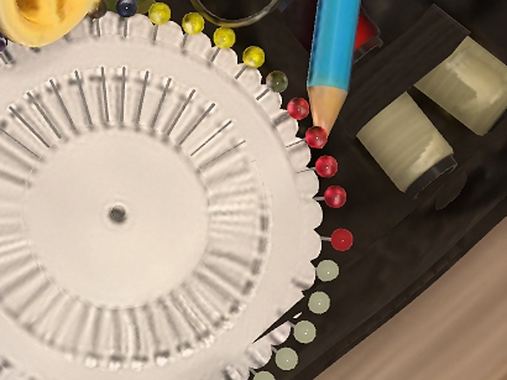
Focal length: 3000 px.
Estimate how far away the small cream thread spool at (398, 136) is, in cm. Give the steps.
Real span ~ 1.7 cm
Edge pixels: (379, 111), (433, 179)
Span in the image = sqrt((433 - 379)**2 + (179 - 111)**2) = 87 px
Distance = focal length * real span / span in the image = 3000 * 1.7 / 87 = 58.6 cm
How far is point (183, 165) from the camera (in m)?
0.555
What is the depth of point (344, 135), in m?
0.580
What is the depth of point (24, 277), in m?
0.546
